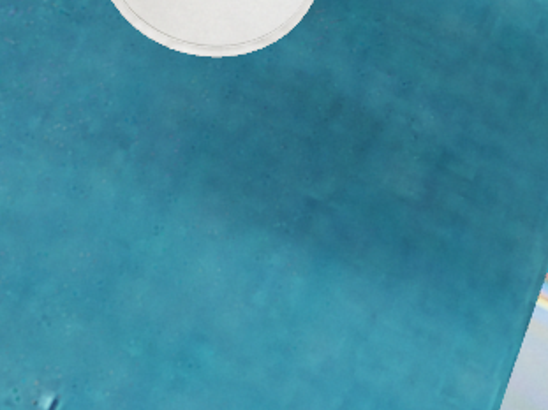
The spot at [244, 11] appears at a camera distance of 0.36 m.
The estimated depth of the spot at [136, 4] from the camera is 0.38 m.
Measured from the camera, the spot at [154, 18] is 0.37 m away.
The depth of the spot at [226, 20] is 0.37 m.
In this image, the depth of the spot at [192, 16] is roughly 0.37 m.
